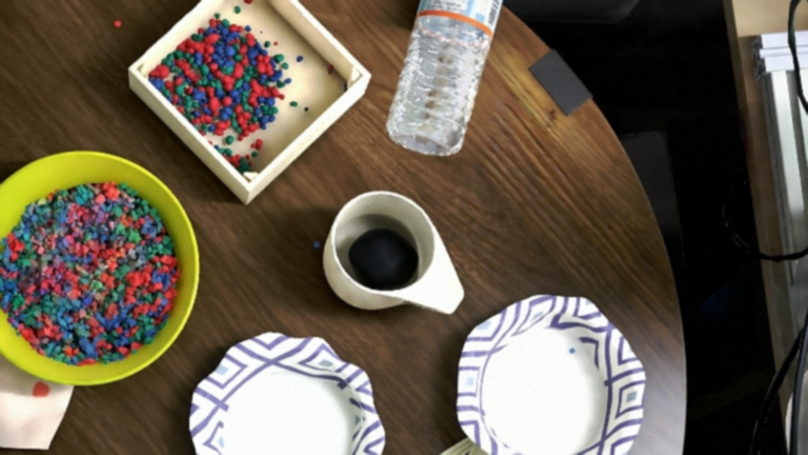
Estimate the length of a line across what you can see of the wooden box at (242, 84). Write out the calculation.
Physical size ≈ 13.9 cm
Opposite edges: (182, 141), (313, 17)
Size in the image = sqrt((313 - 182)^2 + (141 - 17)^2) = 180 px
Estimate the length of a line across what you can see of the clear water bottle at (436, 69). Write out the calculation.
Physical size ≈ 6.2 cm
Opposite edges: (404, 60), (480, 82)
Size in the image = sqrt((480 - 404)^2 + (82 - 60)^2) = 79 px
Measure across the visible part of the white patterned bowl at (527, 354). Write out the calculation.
Physical size ≈ 14.9 cm
Opposite edges: (457, 374), (644, 374)
Size in the image = 644 - 457 = 187 px
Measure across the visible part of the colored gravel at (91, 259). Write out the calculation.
Physical size ≈ 13.8 cm
Opposite edges: (91, 183), (91, 364)
Size in the image = 364 - 183 = 181 px
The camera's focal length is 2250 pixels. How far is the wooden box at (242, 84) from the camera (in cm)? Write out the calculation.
Depth = focal length * physical size / size in the image = 2250 * 13.9 / 180 = 173.8 cm
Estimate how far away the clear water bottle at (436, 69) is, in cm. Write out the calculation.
Depth = focal length * physical size / size in the image = 2250 * 6.2 / 79 = 176.6 cm
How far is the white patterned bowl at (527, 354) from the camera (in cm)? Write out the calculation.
Depth = focal length * physical size / size in the image = 2250 * 14.9 / 187 = 179.3 cm
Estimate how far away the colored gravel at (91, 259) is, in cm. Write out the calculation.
Depth = focal length * physical size / size in the image = 2250 * 13.8 / 181 = 171.5 cm
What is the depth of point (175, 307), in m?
1.709
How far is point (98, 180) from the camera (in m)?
1.727
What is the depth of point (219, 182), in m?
1.776
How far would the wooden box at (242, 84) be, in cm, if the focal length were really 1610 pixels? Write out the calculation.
Depth = focal length * physical size / size in the image = 1610 * 13.9 / 180 = 124.3 cm
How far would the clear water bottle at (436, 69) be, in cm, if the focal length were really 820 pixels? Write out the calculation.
Depth = focal length * physical size / size in the image = 820 * 6.2 / 79 = 64.4 cm
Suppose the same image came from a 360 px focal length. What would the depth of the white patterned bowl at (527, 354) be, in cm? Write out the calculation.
Depth = focal length * physical size / size in the image = 360 * 14.9 / 187 = 28.7 cm
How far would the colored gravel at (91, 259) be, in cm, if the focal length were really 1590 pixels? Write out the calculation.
Depth = focal length * physical size / size in the image = 1590 * 13.8 / 181 = 121.2 cm
